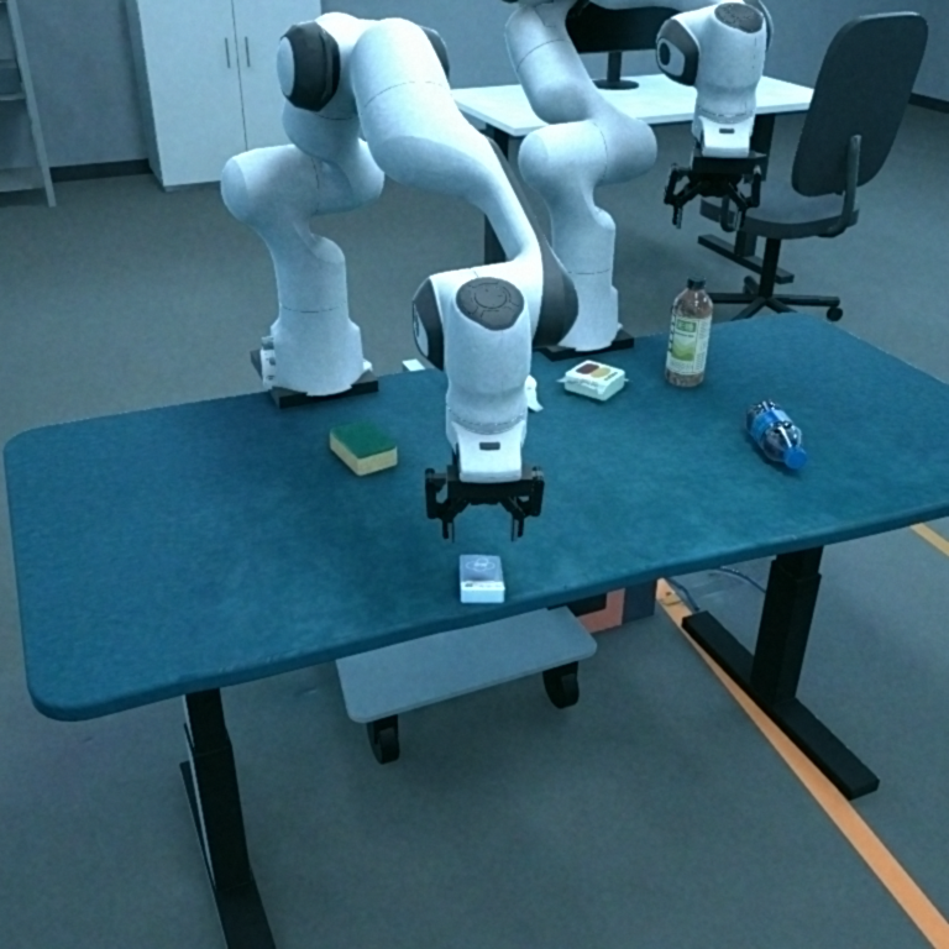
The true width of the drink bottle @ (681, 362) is 6 centimeters.
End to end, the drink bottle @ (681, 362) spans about 17 centimeters.
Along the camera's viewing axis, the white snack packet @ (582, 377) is 175 centimeters out.
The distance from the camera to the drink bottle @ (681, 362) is 177 centimeters.
